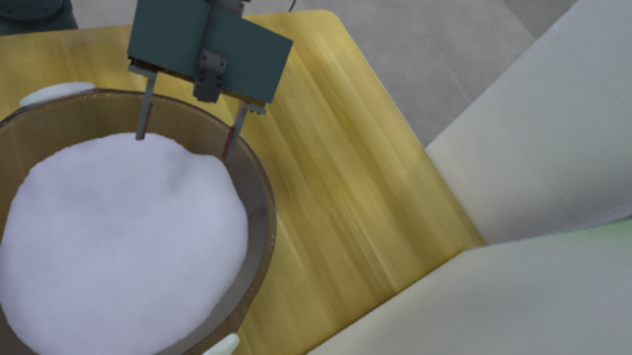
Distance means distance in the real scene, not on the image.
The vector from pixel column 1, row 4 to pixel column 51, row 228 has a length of 58.1 cm.
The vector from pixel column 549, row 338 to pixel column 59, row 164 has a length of 59.0 cm.
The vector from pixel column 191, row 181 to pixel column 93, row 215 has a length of 12.8 cm.
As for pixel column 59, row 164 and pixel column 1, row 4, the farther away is pixel column 1, row 4.
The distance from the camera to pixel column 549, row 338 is 28.9 cm.
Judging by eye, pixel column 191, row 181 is 47.9 cm from the camera.
